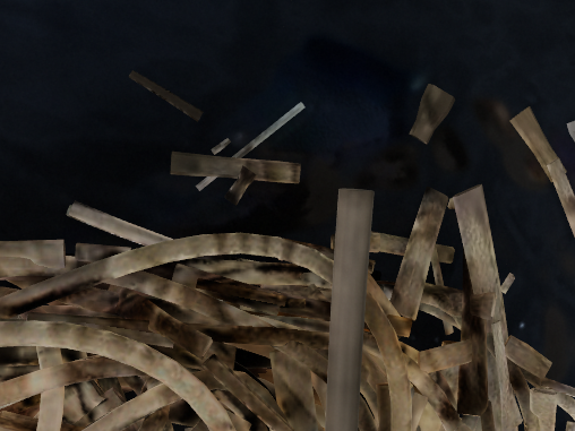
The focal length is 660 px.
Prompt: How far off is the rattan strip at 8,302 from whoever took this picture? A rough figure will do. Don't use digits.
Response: nineteen centimetres

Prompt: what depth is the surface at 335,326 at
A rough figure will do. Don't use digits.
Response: twenty centimetres

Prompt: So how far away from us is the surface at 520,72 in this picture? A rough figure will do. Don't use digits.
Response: thirty-eight centimetres

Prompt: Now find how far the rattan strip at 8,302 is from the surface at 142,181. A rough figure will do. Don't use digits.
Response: fifteen centimetres

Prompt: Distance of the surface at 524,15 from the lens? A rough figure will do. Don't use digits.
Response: thirty-eight centimetres

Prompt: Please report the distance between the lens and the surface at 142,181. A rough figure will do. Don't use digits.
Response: thirty-four centimetres

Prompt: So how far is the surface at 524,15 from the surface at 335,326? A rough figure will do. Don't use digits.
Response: twenty-six centimetres

